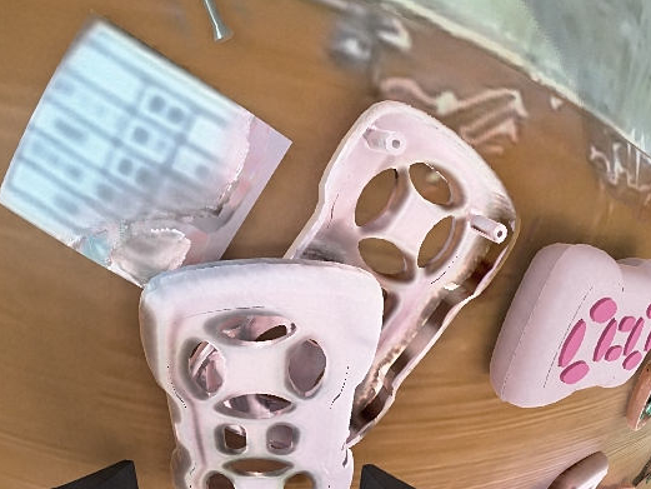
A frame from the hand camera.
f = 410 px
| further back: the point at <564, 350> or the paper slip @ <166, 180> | The point at <564, 350> |
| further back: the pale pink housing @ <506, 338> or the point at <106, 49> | The pale pink housing @ <506, 338> |
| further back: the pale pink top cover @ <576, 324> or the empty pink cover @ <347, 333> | The pale pink top cover |
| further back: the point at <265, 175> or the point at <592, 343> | The point at <592, 343> |
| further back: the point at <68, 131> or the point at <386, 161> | The point at <386, 161> |
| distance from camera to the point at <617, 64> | 4 inches |
